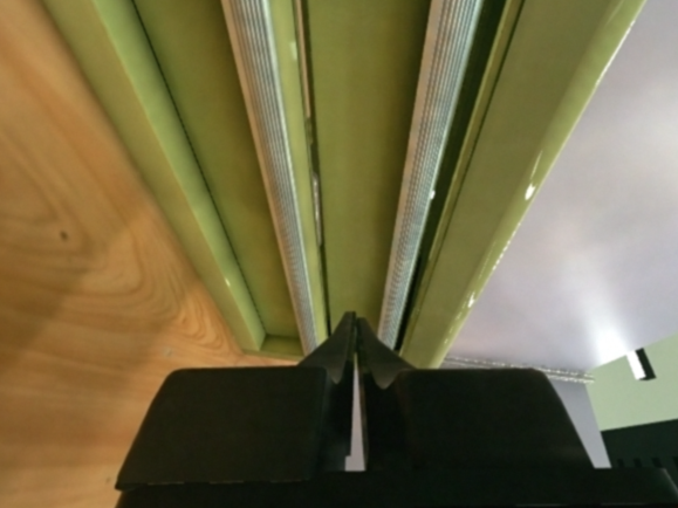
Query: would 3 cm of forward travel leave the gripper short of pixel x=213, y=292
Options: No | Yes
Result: Yes
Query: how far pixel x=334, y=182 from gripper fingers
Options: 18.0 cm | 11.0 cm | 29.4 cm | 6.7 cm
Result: 6.7 cm
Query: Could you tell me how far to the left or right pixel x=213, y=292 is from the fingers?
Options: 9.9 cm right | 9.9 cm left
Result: 9.9 cm left
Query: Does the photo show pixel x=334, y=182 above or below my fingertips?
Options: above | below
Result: above
